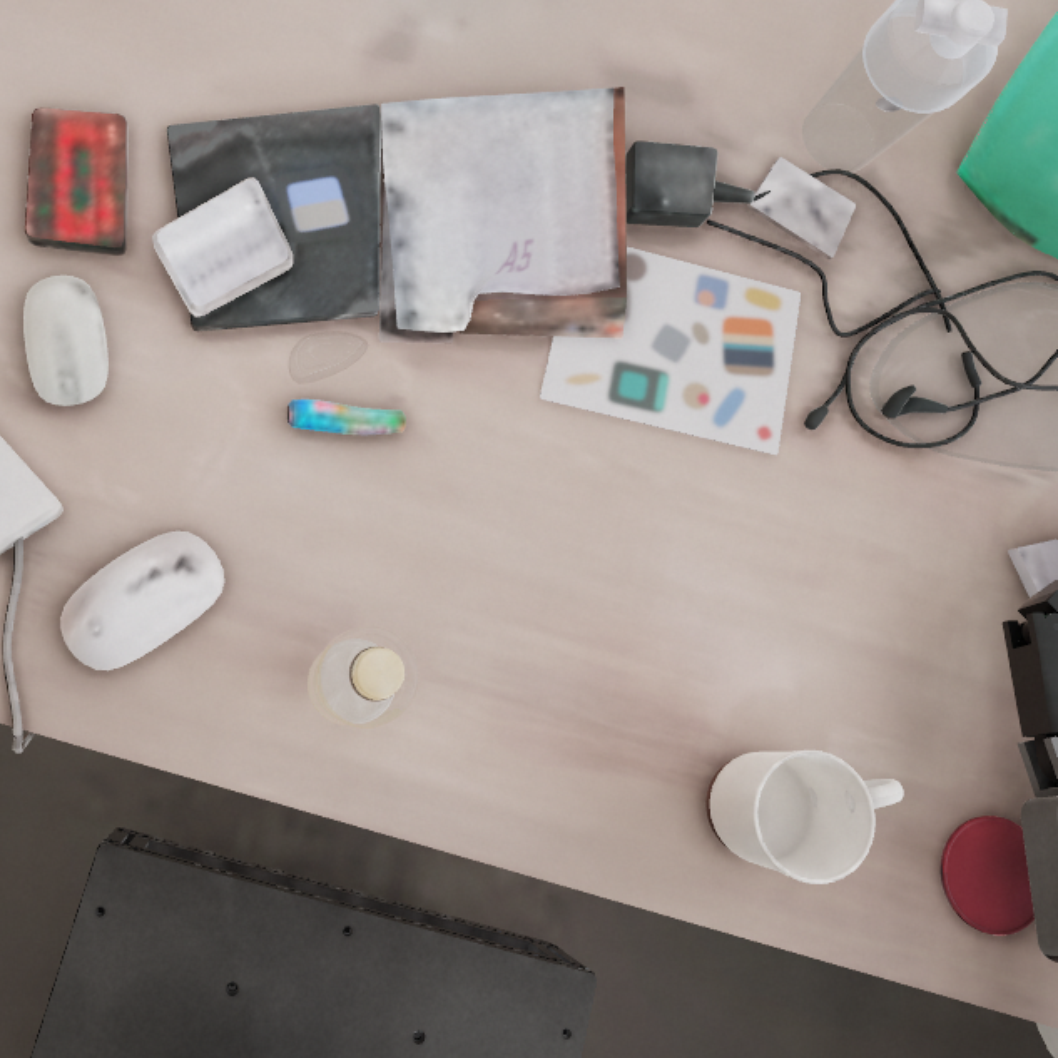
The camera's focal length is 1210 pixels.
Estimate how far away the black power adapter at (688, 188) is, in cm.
100.3
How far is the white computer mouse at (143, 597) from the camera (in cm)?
86.2
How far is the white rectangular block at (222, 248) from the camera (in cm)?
95.0
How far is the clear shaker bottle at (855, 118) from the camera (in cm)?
102.3
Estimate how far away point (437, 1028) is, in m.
1.182
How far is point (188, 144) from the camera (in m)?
0.979
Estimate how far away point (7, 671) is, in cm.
87.4
